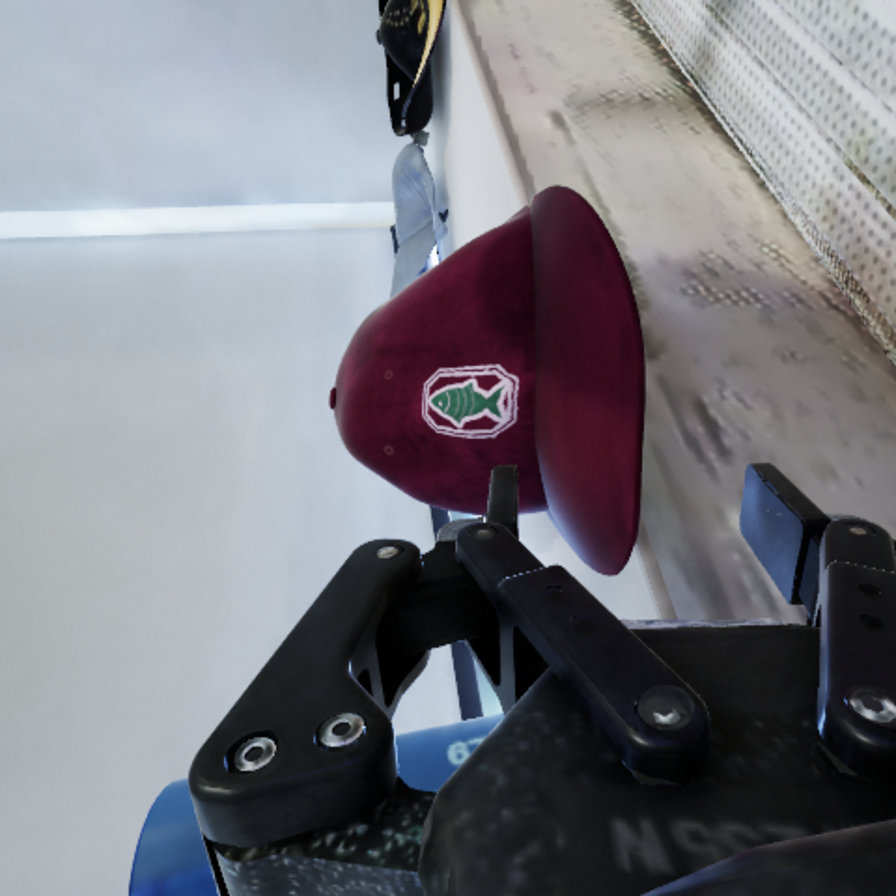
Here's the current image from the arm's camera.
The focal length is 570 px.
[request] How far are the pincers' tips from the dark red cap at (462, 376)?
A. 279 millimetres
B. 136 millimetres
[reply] B
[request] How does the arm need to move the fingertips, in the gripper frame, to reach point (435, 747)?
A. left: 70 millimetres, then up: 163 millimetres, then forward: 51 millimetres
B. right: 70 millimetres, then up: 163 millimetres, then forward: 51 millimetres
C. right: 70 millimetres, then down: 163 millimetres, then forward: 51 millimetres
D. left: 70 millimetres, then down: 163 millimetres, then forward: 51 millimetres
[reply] D
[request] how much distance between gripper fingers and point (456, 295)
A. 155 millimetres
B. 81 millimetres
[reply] A
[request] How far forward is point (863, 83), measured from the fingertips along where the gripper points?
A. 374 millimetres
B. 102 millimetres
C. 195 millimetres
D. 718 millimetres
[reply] C
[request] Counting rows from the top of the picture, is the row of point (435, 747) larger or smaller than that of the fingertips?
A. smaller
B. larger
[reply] B
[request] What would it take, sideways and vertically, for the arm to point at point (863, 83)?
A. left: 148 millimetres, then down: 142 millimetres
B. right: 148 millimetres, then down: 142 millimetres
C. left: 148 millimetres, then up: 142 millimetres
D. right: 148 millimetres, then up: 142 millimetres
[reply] D
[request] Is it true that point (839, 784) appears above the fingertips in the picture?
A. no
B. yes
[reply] A
